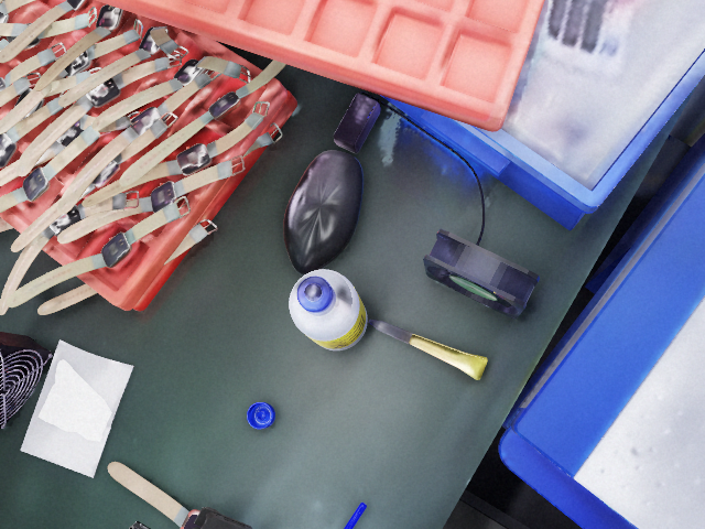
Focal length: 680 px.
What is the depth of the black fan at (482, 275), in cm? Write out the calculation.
Actual span: about 12.0 cm
Endpoints: (431, 250), (528, 298)
Span in the image = sqrt((528 - 431)^2 + (298 - 250)^2) = 108 px
Depth = focal length * actual span / span in the image = 680 * 12.0 / 108 = 75.6 cm
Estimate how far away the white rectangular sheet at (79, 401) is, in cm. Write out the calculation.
Actual span: about 6.7 cm
Endpoints: (67, 431), (87, 383)
Span in the image = sqrt((87 - 67)^2 + (431 - 383)^2) = 52 px
Depth = focal length * actual span / span in the image = 680 * 6.7 / 52 = 87.6 cm
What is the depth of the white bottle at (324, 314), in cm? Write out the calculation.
Actual span: about 7.6 cm
Endpoints: (305, 334), (353, 286)
Span in the image = sqrt((353 - 305)^2 + (334 - 286)^2) = 68 px
Depth = focal length * actual span / span in the image = 680 * 7.6 / 68 = 76.0 cm
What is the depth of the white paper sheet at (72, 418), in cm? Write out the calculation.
Actual span: about 14.8 cm
Endpoints: (56, 463), (96, 354)
Span in the image = sqrt((96 - 56)^2 + (463 - 354)^2) = 116 px
Depth = focal length * actual span / span in the image = 680 * 14.8 / 116 = 86.8 cm
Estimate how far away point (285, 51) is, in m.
0.728
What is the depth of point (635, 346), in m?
0.790
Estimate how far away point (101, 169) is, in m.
0.870
